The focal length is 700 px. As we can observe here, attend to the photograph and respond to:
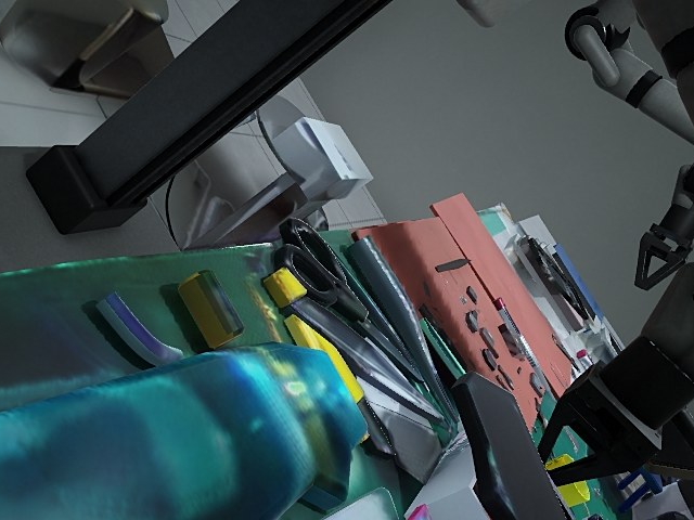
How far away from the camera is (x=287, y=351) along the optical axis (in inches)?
13.36

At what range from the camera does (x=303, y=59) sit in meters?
1.03

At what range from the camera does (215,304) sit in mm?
304

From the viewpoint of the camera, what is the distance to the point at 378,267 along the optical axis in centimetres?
49.8

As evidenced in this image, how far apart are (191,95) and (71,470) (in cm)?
91.8

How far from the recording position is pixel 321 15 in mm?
967

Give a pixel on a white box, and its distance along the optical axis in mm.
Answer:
(324, 153), 1581 mm

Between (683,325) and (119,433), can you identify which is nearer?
(119,433)

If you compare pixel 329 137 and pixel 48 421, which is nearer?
pixel 48 421

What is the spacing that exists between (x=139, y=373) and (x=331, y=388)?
4.98 inches

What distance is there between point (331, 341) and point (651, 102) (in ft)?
3.11

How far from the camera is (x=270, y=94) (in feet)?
3.58

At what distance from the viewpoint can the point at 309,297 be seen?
407 millimetres

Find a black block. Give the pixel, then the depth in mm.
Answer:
(492, 417), 415 mm

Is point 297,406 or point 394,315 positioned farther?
point 394,315

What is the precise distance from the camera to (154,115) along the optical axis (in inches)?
42.47

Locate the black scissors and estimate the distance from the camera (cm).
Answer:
(312, 269), 42.8 cm

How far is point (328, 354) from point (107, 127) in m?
0.87

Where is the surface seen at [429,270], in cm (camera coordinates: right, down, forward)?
(7.5, 0.9, 63.7)

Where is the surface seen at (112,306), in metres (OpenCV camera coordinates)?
(-0.089, 0.017, 0.261)
